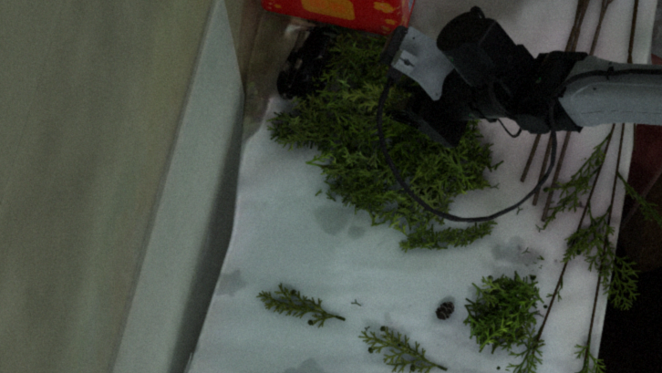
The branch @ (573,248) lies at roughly 2.44 meters from the camera.
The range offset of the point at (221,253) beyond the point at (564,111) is 0.43 meters.
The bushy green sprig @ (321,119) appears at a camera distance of 2.55 meters.
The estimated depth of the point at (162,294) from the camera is 2.35 meters.
